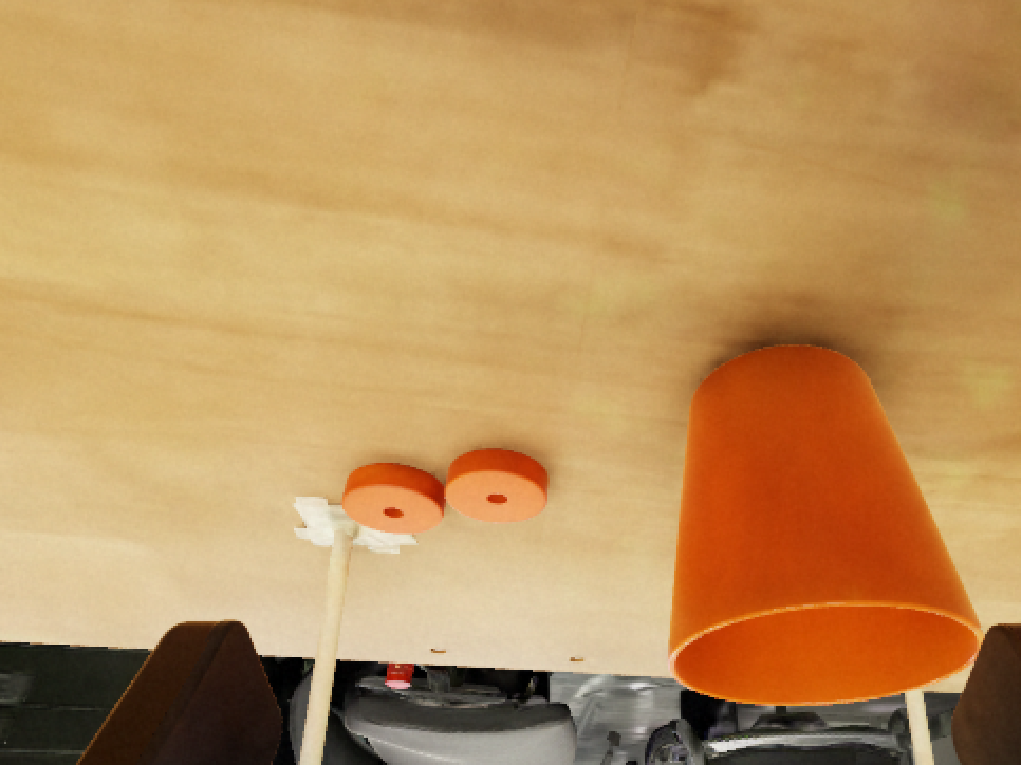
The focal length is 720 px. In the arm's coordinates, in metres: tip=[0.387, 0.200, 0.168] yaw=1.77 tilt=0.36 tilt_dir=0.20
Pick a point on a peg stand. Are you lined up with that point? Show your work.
Peg stand: pixel (313, 514)
Going straight down, the gripper lands at: (616, 145)
Error right in the image: about -0.118 m
Error up in the image: about -0.160 m
Image right, in the arm's axes = (cos(yaw), sin(yaw)) = (cos(1.77), sin(1.77)) = (-0.198, 0.980)
Image up, in the arm's axes = (-sin(yaw), cos(yaw)) = (-0.980, -0.198)
Move = error right * image right + error up * image up = -0.118 * (-0.198, 0.980) + (-0.160) * (-0.980, -0.198) = (0.180, -0.084) m
New position = tip + move = (0.387, 0.200) + (0.180, -0.084) = (0.567, 0.116) m
Distance to move = sqrt(0.180^2 + (-0.084)^2) = 0.199 m
Lined up (within 0.02 m)? 0.199 >= 0.02, so no
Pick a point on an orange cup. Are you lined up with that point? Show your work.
Orange cup: pixel (781, 588)
Going straight down, the gripper lands at: (616, 145)
Error right in the image: about 0.036 m
Error up in the image: about -0.054 m
Image right, in the arm's axes = (cos(yaw), sin(yaw)) = (cos(1.77), sin(1.77)) = (-0.198, 0.980)
Image up, in the arm's axes = (-sin(yaw), cos(yaw)) = (-0.980, -0.198)
Move = error right * image right + error up * image up = 0.036 * (-0.198, 0.980) + (-0.054) * (-0.980, -0.198) = (0.046, 0.046) m
New position = tip + move = (0.387, 0.200) + (0.046, 0.046) = (0.433, 0.246) m
Distance to move = sqrt(0.046^2 + 0.046^2) = 0.065 m
Lined up (within 0.02 m)? 0.065 >= 0.02, so no
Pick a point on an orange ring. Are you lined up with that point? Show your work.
Orange ring: pixel (406, 499)
Going straight down, the gripper lands at: (616, 145)
Error right in the image: about -0.074 m
Error up in the image: about -0.135 m
Image right, in the arm's axes = (cos(yaw), sin(yaw)) = (cos(1.77), sin(1.77)) = (-0.198, 0.980)
Image up, in the arm's axes = (-sin(yaw), cos(yaw)) = (-0.980, -0.198)
Move = error right * image right + error up * image up = -0.074 * (-0.198, 0.980) + (-0.135) * (-0.980, -0.198) = (0.147, -0.046) m
New position = tip + move = (0.387, 0.200) + (0.147, -0.046) = (0.534, 0.154) m
Distance to move = sqrt(0.147^2 + (-0.046)^2) = 0.154 m
Lined up (within 0.02 m)? 0.154 >= 0.02, so no
